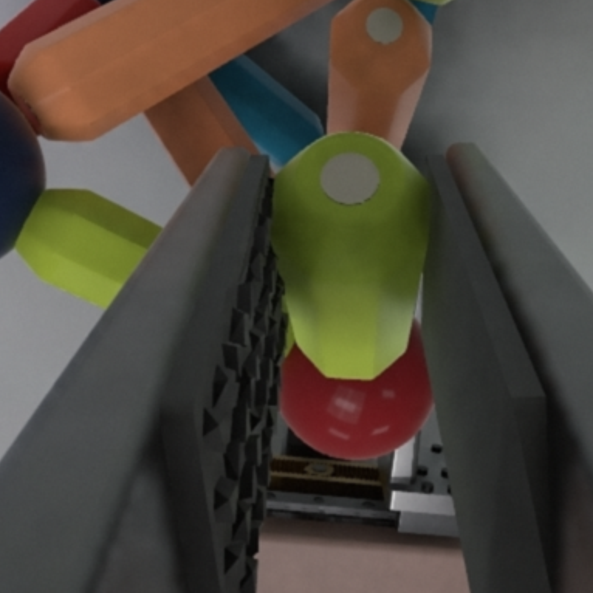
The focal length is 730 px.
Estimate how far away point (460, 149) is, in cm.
8.2
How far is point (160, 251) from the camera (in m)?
0.06
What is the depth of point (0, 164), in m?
0.11
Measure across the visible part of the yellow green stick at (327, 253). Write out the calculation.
True size ≈ 1.7 cm
Edges: (272, 250), (423, 260)
Size in the image = √((423 − 272)² + (260 − 250)²) = 151 px
